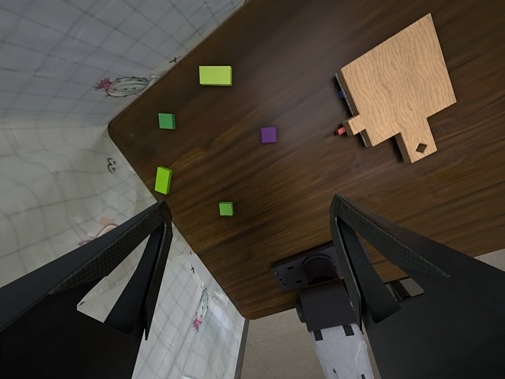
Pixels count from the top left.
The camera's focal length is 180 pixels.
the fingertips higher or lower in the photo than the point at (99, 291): higher
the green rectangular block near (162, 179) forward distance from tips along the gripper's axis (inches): 9.4
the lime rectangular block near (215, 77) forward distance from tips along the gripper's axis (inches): 11.4
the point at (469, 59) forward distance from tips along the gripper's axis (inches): 9.5
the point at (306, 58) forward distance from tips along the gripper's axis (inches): 11.2
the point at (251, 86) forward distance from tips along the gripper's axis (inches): 11.2
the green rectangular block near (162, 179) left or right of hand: left
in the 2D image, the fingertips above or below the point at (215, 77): below
